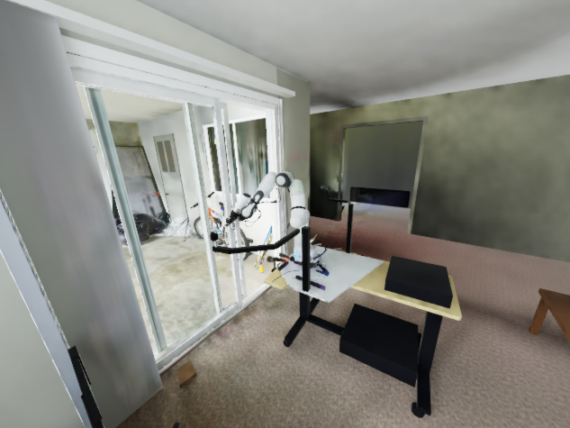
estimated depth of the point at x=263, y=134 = 2.82 m
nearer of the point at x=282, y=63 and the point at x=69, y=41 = the point at x=69, y=41
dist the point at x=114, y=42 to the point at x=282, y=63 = 1.35 m
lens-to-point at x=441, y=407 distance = 1.27 m
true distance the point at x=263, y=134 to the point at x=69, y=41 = 2.01 m
